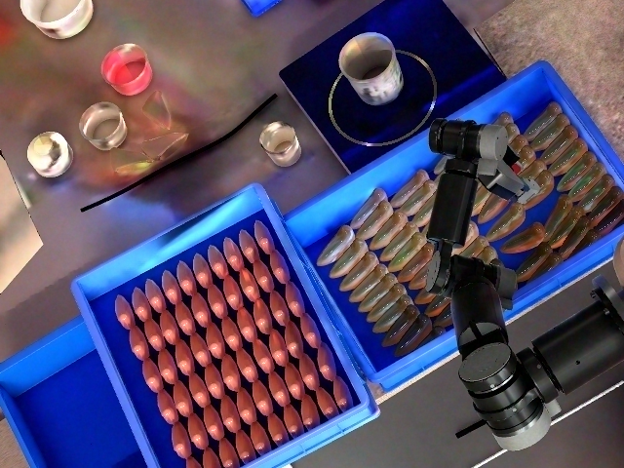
Input: What's the distance from my viewpoint to the cylindrical container at <379, 80>? (Unit: m) Answer in a sentence.
Output: The cylindrical container at <379, 80> is at a depth of 4.63 metres.
Input: In this picture, how far from the camera is the glossy brown teardrop at <378, 290>? (Unit: m) Answer in a sentence.
Output: The camera's distance to the glossy brown teardrop at <378, 290> comes out to 4.52 metres.
Input: Less than 8.7 metres between the lens and the spot at pixel <131, 336>? Answer yes or no.
Output: Yes.
